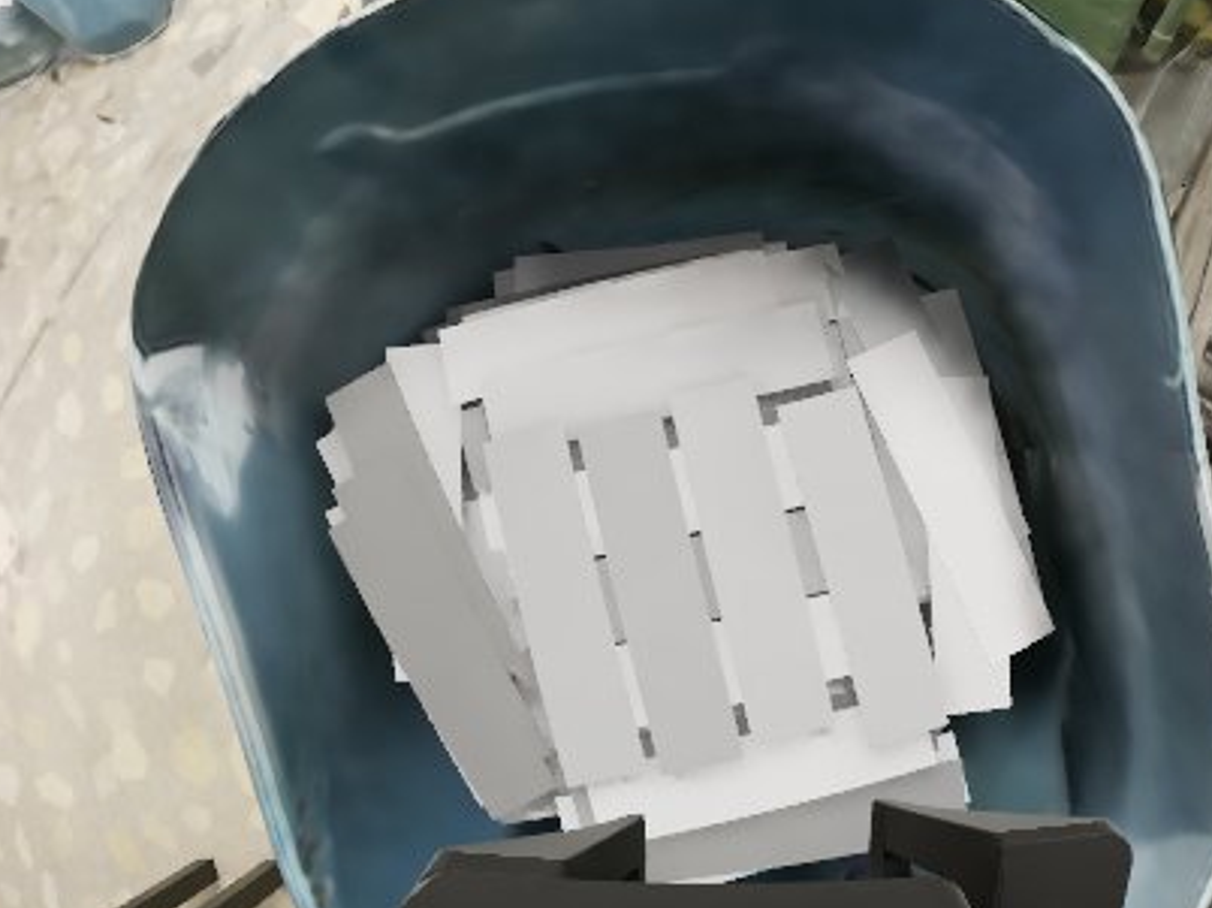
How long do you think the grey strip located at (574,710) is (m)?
0.150 meters
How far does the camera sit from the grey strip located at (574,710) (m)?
0.338 meters
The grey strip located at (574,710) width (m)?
0.036 meters
